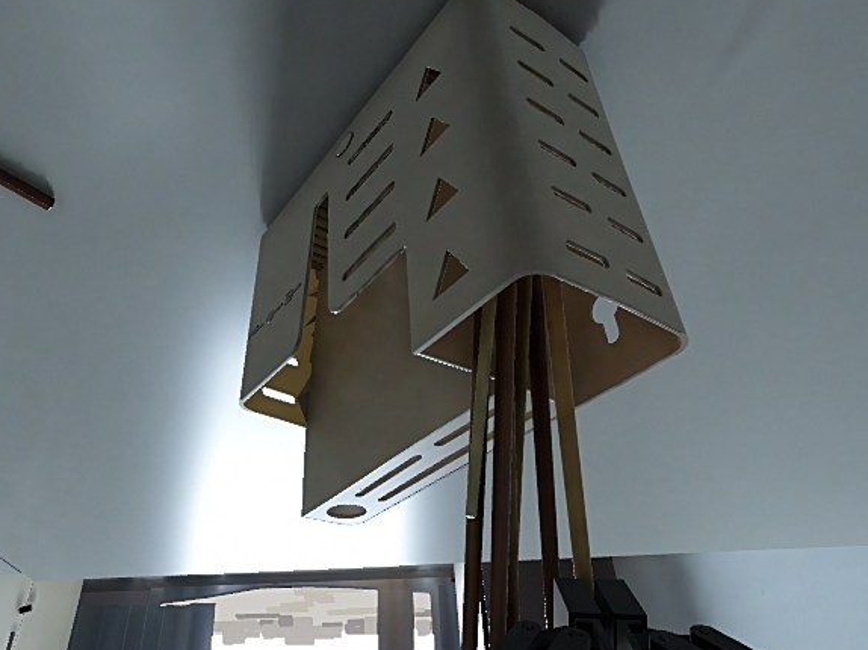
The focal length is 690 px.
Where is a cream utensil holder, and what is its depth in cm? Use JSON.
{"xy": [431, 244], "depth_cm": 24.0}
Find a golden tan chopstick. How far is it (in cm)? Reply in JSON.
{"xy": [566, 402], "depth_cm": 21.8}
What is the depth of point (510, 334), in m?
0.236
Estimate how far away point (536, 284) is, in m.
0.265
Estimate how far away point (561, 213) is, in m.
0.216
